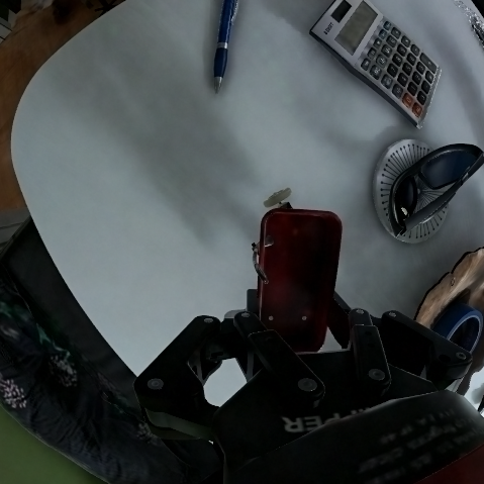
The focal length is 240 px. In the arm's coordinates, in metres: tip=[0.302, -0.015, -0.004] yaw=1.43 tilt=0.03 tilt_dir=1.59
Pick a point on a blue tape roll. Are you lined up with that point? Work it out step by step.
Blue tape roll: pixel (473, 333)
Where the gripper would land: (278, 277)
Gap right in the picture ≈ 0.270 m
Gap up in the picture ≈ -0.079 m
Picture right, in the arm's axes = (cos(yaw), sin(yaw)) = (cos(1.43), sin(1.43)) = (0.140, 0.990)
Picture up, in the arm's axes = (-sin(yaw), cos(yaw)) = (-0.990, 0.140)
Move = gap right · picture right + gap up · picture up = 0.270 · (0.140, 0.990) + (-0.079) · (-0.990, 0.140) = (0.116, 0.256) m
Goal = tip + move = (0.302, -0.015) + (0.116, 0.256) = (0.418, 0.241) m
Length of the move = √(0.116² + 0.256²) = 0.281 m
Lined up (within 0.02 m)? 0.281 ≥ 0.02, so no
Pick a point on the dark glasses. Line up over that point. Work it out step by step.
Dark glasses: pixel (439, 163)
Where the gripper would land: (278, 277)
Gap right in the picture ≈ 0.159 m
Gap up in the picture ≈ 0.119 m
Picture right, in the arm's axes = (cos(yaw), sin(yaw)) = (cos(1.43), sin(1.43)) = (0.140, 0.990)
Picture up, in the arm's axes = (-sin(yaw), cos(yaw)) = (-0.990, 0.140)
Move = gap right · picture right + gap up · picture up = 0.159 · (0.140, 0.990) + 0.119 · (-0.990, 0.140) = (-0.096, 0.174) m
Goal = tip + move = (0.302, -0.015) + (-0.096, 0.174) = (0.206, 0.159) m
Length of the move = √((-0.096)² + 0.174²) = 0.199 m
Lined up already (within 0.02 m)? 0.199 ≥ 0.02, so no
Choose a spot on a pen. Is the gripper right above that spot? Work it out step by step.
Pen: pixel (222, 36)
Where the gripper would land: (278, 277)
Gap right in the picture ≈ -0.056 m
Gap up in the picture ≈ 0.215 m
Picture right, in the arm's axes = (cos(yaw), sin(yaw)) = (cos(1.43), sin(1.43)) = (0.140, 0.990)
Picture up, in the arm's axes = (-sin(yaw), cos(yaw)) = (-0.990, 0.140)
Move = gap right · picture right + gap up · picture up = -0.056 · (0.140, 0.990) + 0.215 · (-0.990, 0.140) = (-0.221, -0.025) m
Goal = tip + move = (0.302, -0.015) + (-0.221, -0.025) = (0.081, -0.040) m
Length of the move = √((-0.221)² + (-0.025)²) = 0.222 m
Lined up (within 0.02 m)? 0.222 ≥ 0.02, so no
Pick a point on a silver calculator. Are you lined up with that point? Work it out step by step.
Silver calculator: pixel (407, 92)
Where the gripper would land: (278, 277)
Gap right in the picture ≈ 0.121 m
Gap up in the picture ≈ 0.186 m
Picture right, in the arm's axes = (cos(yaw), sin(yaw)) = (cos(1.43), sin(1.43)) = (0.140, 0.990)
Picture up, in the arm's axes = (-sin(yaw), cos(yaw)) = (-0.990, 0.140)
Move = gap right · picture right + gap up · picture up = 0.121 · (0.140, 0.990) + 0.186 · (-0.990, 0.140) = (-0.167, 0.146) m
Goal = tip + move = (0.302, -0.015) + (-0.167, 0.146) = (0.135, 0.131) m
Length of the move = √((-0.167)² + 0.146²) = 0.222 m
Lined up (within 0.02 m)? 0.222 ≥ 0.02, so no
